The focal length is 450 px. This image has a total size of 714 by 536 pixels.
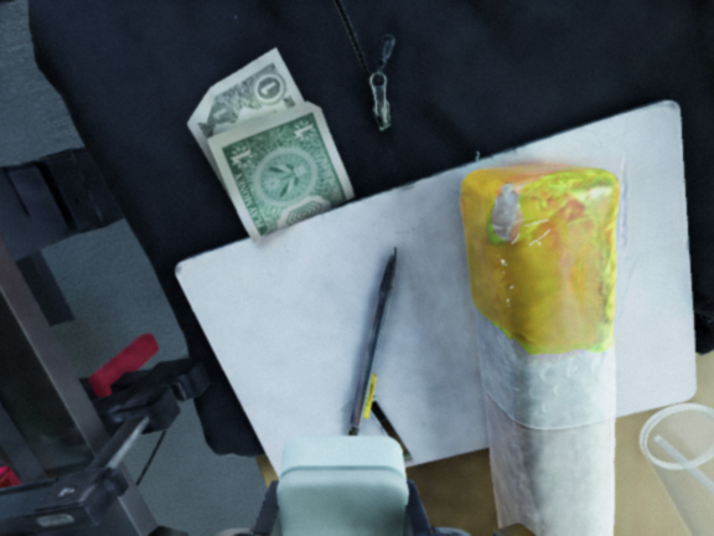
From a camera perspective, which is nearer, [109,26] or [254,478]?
[109,26]

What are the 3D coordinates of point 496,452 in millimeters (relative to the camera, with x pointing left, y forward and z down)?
(-87, 281, 115)

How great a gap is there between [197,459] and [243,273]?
1.19 metres

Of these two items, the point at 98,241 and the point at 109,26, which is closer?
the point at 109,26

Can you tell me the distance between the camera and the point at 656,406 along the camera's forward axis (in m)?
0.31

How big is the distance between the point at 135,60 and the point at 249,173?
0.287 ft

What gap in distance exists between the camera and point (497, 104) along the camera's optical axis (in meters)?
0.25

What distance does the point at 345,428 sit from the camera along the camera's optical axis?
1.032 ft

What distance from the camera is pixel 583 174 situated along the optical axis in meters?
0.20

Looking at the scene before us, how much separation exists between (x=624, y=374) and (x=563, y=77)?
0.626ft

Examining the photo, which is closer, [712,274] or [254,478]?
[712,274]

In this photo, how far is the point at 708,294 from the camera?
273mm

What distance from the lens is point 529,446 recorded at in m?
0.24

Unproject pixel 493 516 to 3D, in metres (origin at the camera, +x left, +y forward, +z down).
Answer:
(-0.113, 0.372, 0.205)

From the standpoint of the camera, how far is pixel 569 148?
0.25 metres

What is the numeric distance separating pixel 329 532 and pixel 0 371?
0.20 metres

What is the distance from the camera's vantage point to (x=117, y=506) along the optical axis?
0.27m
